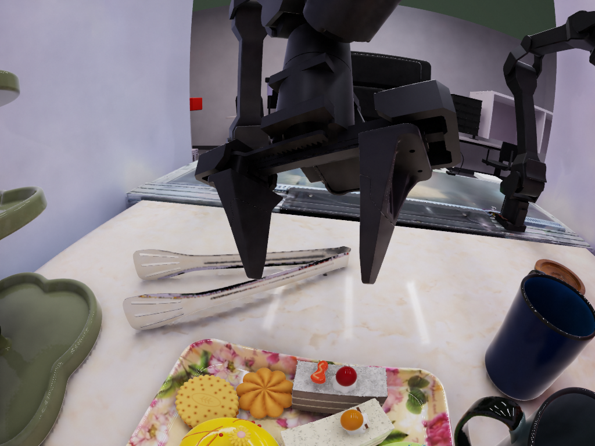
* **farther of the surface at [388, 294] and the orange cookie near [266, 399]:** surface at [388, 294]
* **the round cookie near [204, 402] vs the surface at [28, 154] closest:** round cookie near [204, 402]
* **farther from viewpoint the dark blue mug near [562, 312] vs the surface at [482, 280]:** surface at [482, 280]
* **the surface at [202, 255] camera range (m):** 0.304
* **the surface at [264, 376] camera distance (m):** 0.181
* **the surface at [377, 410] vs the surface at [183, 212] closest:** surface at [377, 410]
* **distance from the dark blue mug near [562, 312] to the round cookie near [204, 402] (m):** 0.327
